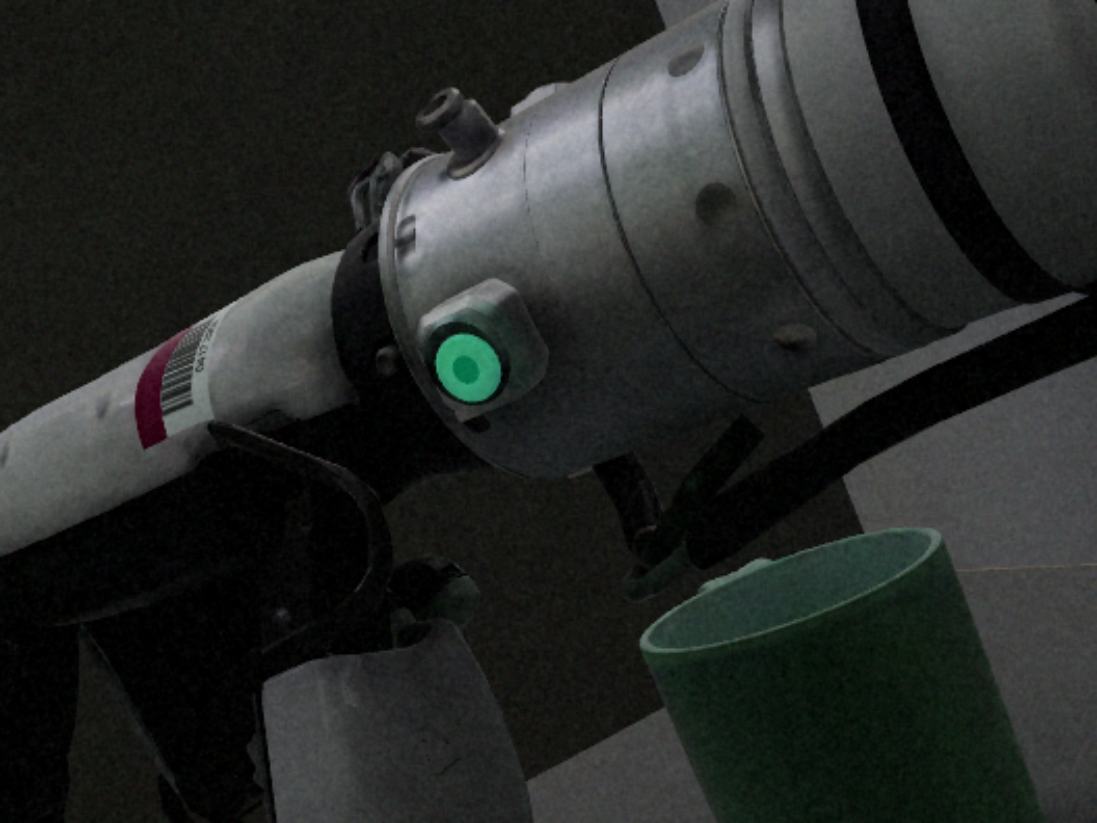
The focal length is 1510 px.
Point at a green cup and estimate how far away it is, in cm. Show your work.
Pixel: (908, 807)
Opposite edges: (715, 820), (1007, 711)
Size in pixels = sqrt((1007 - 715)**2 + (820 - 711)**2) = 312 px
Real size ~ 8.0 cm
Depth = focal length * real size / size in pixels = 1510 * 8.0 / 312 = 38.7 cm
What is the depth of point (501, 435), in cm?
23.5
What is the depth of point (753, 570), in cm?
45.4
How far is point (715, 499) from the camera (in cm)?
24.4
